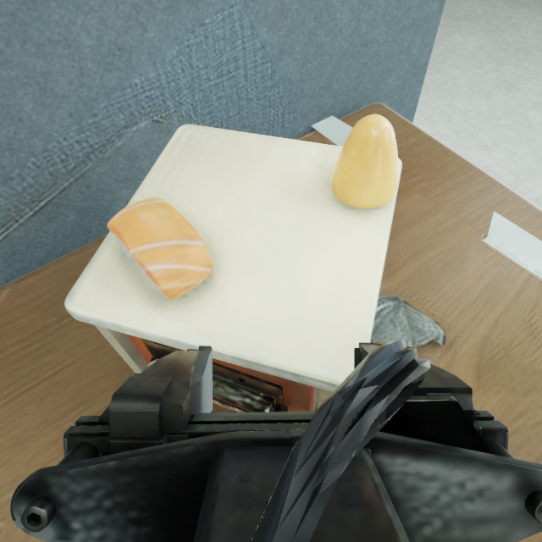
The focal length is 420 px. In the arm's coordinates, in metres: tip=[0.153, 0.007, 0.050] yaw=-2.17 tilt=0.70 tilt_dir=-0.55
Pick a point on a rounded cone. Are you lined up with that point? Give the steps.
Rounded cone: at (364, 148)
Spot straight below the gripper: (287, 458)
Gap right in the picture ≈ 0.042 m
Gap up in the picture ≈ 0.114 m
Picture right, in the arm's axes = (cos(yaw), sin(yaw)) = (cos(-2.17), sin(-2.17)) = (-0.564, -0.826)
Picture up, in the arm's axes = (-sin(yaw), cos(yaw)) = (0.826, -0.564)
Move = gap right × picture right + gap up × picture up = 0.042 × (-0.564, -0.826) + 0.114 × (0.826, -0.564) = (0.070, -0.099) m
Goal = tip + move = (0.153, 0.007) + (0.070, -0.099) = (0.223, -0.092) m
Distance to move = √(0.070² + (-0.099)²) = 0.121 m
Lined up (within 0.02 m)? 0.121 ≥ 0.02, so no
